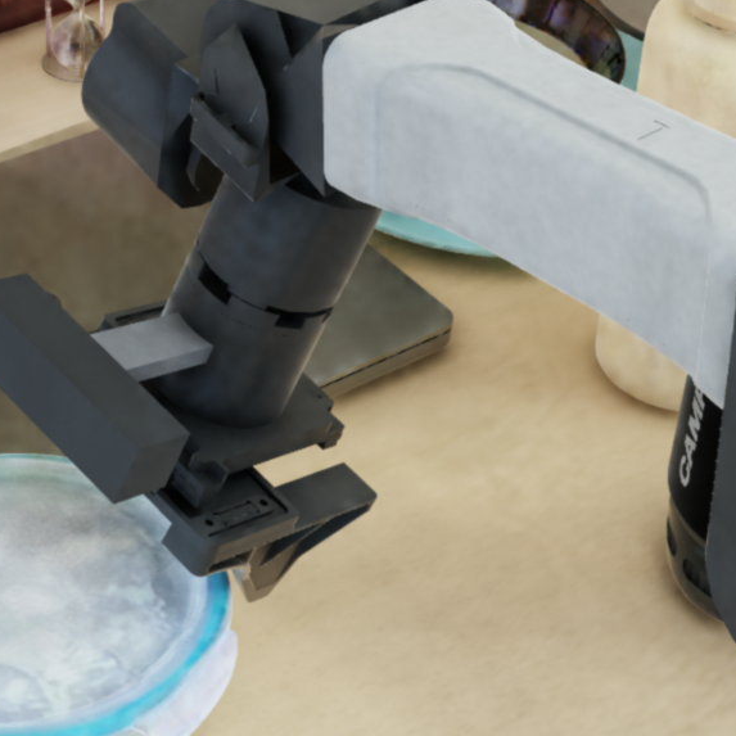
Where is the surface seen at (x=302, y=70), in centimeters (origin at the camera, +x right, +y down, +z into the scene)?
(-2.1, -9.5, 68.4)

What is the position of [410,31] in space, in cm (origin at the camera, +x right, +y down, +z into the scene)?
(1.3, -10.6, 67.5)

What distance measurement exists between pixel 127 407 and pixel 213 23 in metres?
0.132

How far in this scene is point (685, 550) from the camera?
95.3 centimetres

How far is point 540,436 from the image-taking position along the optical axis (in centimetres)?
105.6

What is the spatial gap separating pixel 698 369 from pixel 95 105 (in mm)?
296

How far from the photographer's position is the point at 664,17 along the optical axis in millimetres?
978

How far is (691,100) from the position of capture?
38.17 inches

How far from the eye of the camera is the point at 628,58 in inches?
51.88

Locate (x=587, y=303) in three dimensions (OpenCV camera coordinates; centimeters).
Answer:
(6.5, -1.9, 63.7)

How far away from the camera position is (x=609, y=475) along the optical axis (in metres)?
1.036

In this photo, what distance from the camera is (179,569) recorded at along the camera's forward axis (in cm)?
85.9

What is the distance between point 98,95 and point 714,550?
316 millimetres

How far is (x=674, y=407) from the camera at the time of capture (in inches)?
42.15

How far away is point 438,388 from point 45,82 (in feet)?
1.083

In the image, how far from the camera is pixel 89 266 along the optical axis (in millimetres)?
1109
